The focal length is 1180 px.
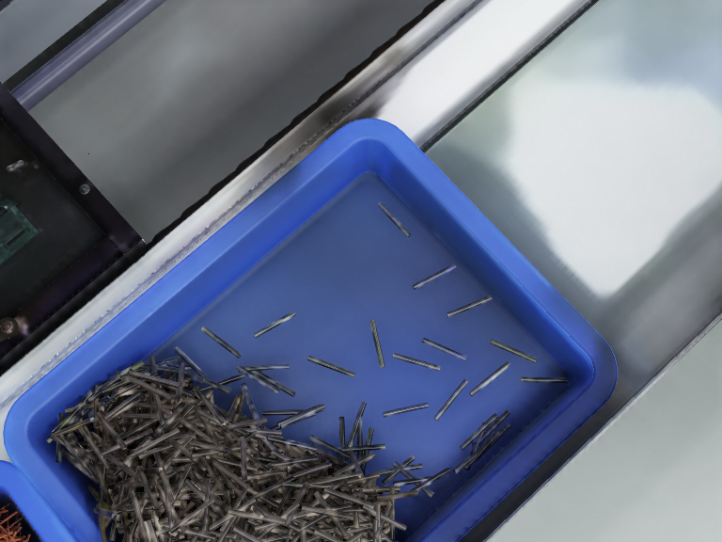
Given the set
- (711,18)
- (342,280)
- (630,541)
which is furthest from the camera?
(630,541)

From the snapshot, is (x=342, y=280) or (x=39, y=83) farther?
(x=39, y=83)

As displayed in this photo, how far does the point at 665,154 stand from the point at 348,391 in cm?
20.3

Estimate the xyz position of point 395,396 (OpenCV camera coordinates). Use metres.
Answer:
(0.016, 0.060, 0.566)

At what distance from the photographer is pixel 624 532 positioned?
0.669m

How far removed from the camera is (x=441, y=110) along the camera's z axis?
0.612m

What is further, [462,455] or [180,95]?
[180,95]

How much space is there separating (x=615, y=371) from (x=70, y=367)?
25.0 centimetres

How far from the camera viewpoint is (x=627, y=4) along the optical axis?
24.65 inches

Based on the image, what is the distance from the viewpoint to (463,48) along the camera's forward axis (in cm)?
62.1

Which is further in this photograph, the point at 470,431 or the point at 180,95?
the point at 180,95

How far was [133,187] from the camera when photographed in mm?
728

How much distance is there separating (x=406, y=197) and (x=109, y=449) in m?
0.187

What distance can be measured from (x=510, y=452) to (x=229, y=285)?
15.9 centimetres

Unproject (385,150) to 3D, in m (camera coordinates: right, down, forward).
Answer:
(0.012, -0.059, 0.573)

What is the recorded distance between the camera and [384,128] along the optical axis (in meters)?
0.572

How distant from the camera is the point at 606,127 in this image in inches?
23.92

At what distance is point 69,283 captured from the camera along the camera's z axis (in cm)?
58.2

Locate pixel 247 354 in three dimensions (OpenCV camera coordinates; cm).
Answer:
(-5.5, 4.0, 57.3)

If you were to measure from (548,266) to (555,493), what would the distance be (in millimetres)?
157

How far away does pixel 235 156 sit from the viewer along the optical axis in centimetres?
73.2

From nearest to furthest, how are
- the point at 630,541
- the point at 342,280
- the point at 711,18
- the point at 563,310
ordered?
the point at 563,310 → the point at 342,280 → the point at 711,18 → the point at 630,541
